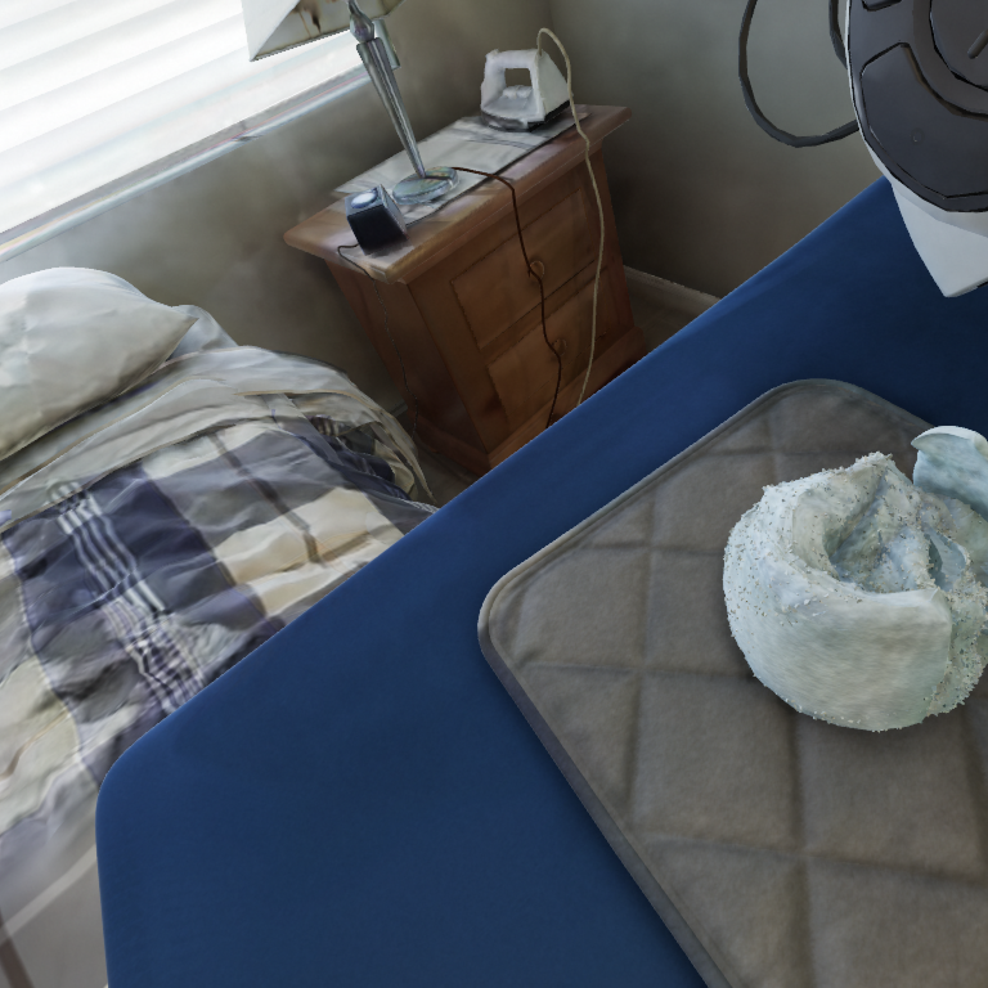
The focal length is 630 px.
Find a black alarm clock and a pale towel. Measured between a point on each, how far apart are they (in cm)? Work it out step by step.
Black alarm clock: pixel (371, 234), depth ≈ 106.1 cm
Pale towel: pixel (880, 587), depth ≈ 16.6 cm
Gap across the image ≈ 63.1 cm
Depth gap = 106.1 - 16.6 = 89.5 cm
Total distance = √(gap across the image² + depth gap²) = √(63.1² + 89.5²) = 109.5 cm
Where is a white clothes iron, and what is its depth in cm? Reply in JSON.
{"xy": [508, 102], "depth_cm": 130.2}
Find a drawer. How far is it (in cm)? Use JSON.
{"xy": [529, 375], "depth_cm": 144.5}
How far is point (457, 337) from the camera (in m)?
1.26
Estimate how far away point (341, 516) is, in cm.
64.6
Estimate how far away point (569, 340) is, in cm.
149.2
